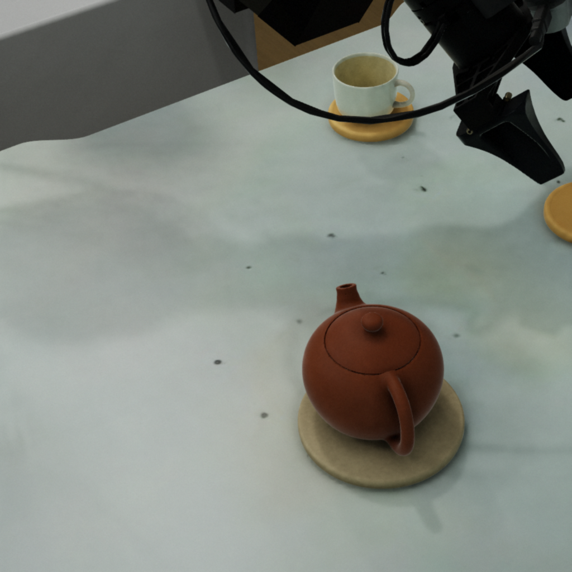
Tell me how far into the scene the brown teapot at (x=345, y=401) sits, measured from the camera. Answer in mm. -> About 682 millimetres from the camera.
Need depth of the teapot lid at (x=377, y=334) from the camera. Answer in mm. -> Close to 690 millimetres.
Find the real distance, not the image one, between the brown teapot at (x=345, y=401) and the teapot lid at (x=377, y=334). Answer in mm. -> About 45 millimetres apart.
